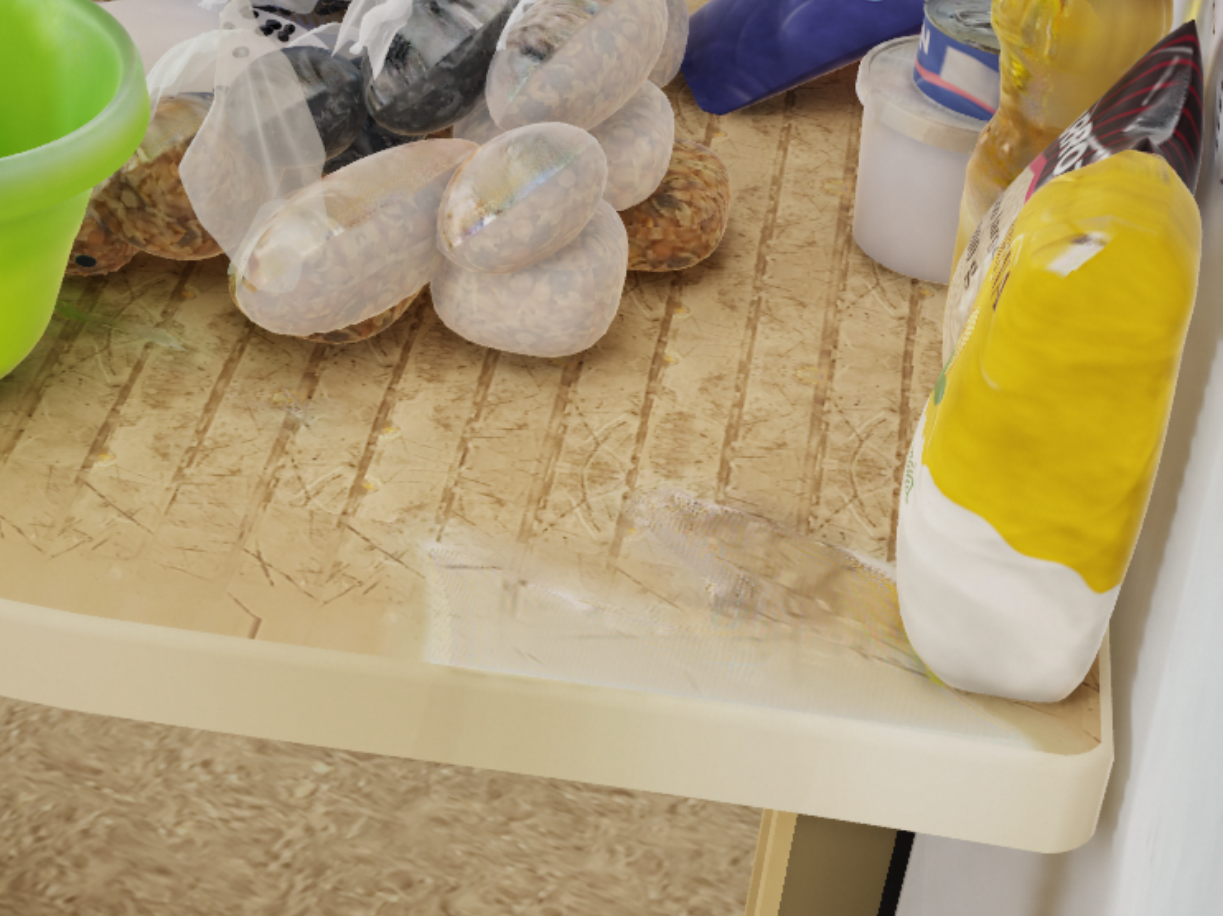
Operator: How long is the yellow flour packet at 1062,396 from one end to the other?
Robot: approximately 0.21m
